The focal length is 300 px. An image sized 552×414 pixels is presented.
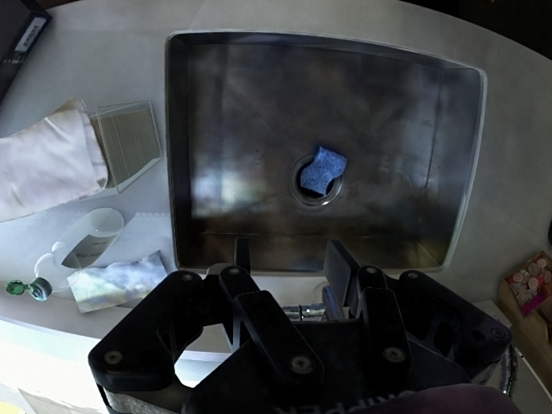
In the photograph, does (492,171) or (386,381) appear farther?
(492,171)

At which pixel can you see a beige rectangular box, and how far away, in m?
(131, 119), 0.345 m

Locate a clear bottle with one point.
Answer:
[61, 260]

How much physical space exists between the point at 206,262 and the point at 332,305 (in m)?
0.247

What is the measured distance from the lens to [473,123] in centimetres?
49.6

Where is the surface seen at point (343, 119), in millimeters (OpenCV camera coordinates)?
(146, -185, 621)

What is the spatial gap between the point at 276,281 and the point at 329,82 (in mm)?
411

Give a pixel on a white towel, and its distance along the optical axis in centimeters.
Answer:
(7, 167), 26.1 centimeters

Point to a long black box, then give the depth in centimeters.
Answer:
(15, 46), 30.6 centimeters

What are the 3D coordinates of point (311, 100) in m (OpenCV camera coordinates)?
(0.076, -0.219, 0.599)

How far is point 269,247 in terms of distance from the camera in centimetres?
63.8

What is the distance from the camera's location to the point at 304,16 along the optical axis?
39.2cm

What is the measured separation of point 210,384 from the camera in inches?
2.55

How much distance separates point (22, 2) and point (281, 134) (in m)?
0.553

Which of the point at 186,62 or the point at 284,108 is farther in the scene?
the point at 284,108

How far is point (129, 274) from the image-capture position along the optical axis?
0.517 metres

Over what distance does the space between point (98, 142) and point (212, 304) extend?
0.246 meters

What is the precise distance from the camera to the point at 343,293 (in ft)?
0.457

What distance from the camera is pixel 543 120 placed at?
477mm

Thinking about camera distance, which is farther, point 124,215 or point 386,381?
point 124,215

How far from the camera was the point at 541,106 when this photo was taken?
0.465 metres
